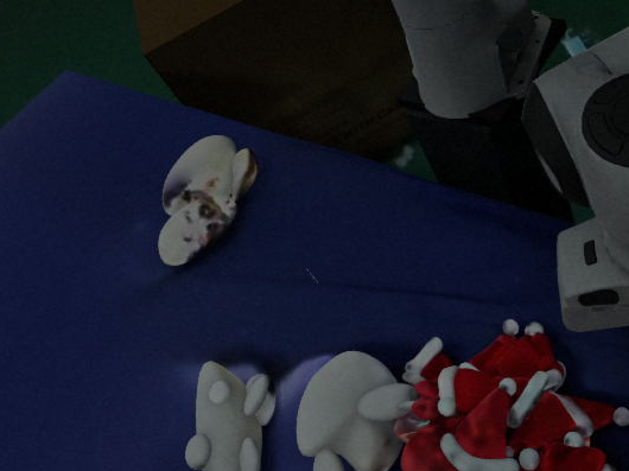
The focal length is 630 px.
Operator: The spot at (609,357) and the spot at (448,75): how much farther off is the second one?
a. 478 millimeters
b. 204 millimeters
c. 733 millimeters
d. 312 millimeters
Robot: b
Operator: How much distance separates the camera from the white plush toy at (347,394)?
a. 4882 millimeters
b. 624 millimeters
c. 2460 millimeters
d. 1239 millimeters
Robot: b
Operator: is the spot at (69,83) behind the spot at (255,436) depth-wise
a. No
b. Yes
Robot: b
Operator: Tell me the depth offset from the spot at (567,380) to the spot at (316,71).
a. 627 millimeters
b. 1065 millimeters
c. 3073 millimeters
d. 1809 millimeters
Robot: b
